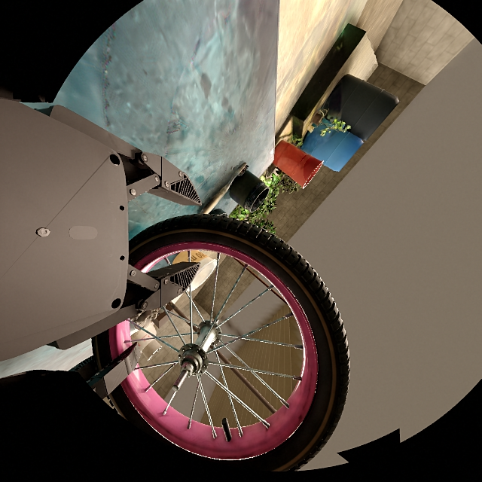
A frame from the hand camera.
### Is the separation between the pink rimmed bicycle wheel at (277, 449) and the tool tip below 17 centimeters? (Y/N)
N.

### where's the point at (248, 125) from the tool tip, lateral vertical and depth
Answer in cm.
Right: 6 centimeters, then up: 21 centimeters, then forward: 10 centimeters.

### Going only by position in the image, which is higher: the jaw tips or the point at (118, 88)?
In the image, the point at (118, 88) appears higher than the jaw tips.

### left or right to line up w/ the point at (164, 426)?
Left.

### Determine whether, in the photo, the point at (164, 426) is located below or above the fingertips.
In the photo, the point at (164, 426) is below the fingertips.

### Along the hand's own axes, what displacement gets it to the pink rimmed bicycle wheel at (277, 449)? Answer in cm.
Right: 11 centimeters, then down: 29 centimeters, then forward: 1 centimeter.

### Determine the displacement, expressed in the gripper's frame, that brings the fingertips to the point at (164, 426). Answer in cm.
The TCP reaches the point at (164, 426) after a tool-frame translation of 6 centimeters left, 31 centimeters down and 1 centimeter forward.

